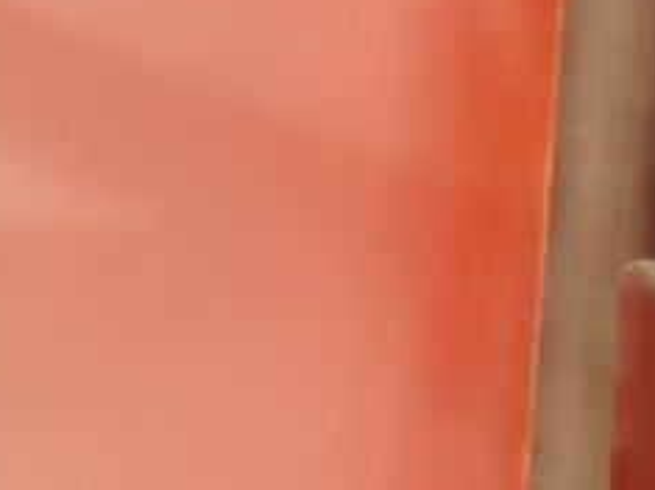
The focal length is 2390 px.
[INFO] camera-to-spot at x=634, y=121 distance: 14.2 centimetres
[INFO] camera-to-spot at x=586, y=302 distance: 14.8 centimetres
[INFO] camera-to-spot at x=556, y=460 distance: 15.3 centimetres
